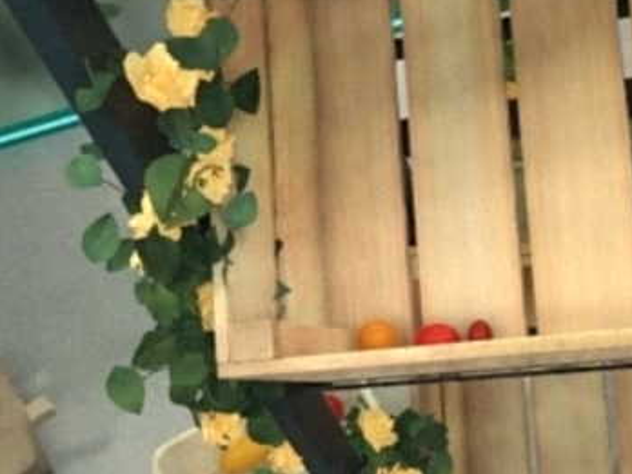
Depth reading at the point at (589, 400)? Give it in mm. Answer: 910
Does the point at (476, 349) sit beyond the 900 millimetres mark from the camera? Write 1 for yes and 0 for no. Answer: 0
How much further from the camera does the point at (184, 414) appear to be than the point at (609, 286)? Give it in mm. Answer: 1264
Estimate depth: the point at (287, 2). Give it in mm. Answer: 679
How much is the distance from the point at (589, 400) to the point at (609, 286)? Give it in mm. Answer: 344
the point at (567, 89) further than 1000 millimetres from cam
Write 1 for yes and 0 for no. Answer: 0
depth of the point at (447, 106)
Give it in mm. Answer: 657
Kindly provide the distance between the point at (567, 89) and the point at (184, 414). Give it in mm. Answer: 1363
